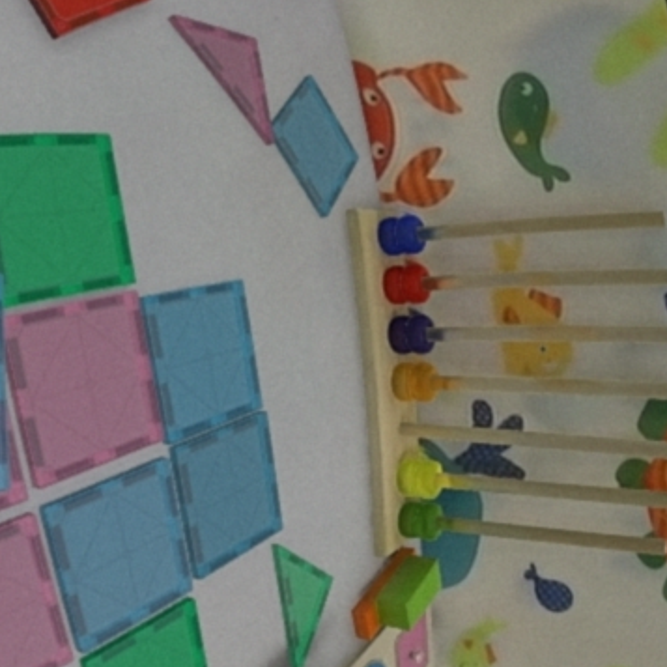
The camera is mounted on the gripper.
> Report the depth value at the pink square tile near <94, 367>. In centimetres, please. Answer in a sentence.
That's 27.5 cm.
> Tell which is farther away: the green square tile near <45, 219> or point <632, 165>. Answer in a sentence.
Point <632, 165> is further away.
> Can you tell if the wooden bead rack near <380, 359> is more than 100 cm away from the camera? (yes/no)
No
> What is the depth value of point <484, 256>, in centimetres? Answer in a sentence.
It's about 48.6 cm away.
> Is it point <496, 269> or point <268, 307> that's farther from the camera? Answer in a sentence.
It would be point <496, 269>.
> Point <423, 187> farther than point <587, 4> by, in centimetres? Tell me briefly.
Roughly 10.5 cm.
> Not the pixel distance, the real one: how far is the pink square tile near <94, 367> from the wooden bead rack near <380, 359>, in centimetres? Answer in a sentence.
My estimate is 24.9 cm.
